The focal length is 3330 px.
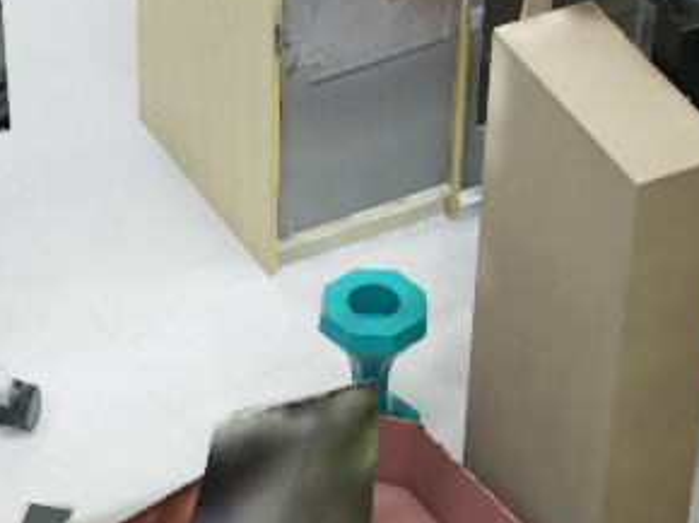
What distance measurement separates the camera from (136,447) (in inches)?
160.95

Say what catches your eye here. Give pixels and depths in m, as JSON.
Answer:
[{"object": "teal stand", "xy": [353, 312], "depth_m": 4.025}, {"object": "tall carton", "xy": [574, 124], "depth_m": 3.500}]

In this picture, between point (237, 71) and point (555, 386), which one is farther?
point (237, 71)

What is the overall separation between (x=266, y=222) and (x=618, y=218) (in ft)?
2.97

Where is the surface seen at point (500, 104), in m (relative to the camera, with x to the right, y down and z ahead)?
(0.165, -0.171, 3.650)

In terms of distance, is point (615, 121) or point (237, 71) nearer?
point (615, 121)

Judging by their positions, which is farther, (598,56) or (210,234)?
(210,234)

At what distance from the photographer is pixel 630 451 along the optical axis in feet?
12.05

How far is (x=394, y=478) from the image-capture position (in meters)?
4.04

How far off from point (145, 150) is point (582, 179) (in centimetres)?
114.6

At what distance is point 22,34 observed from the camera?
4735mm

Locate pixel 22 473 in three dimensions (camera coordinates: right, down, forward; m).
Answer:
(-0.398, 0.258, 4.046)

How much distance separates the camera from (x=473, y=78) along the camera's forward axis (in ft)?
14.18

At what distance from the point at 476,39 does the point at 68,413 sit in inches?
28.08

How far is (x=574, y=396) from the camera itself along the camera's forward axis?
368.9 centimetres

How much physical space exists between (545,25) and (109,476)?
33.09 inches

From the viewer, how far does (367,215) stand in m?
4.36

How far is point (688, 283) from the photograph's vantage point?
11.637ft
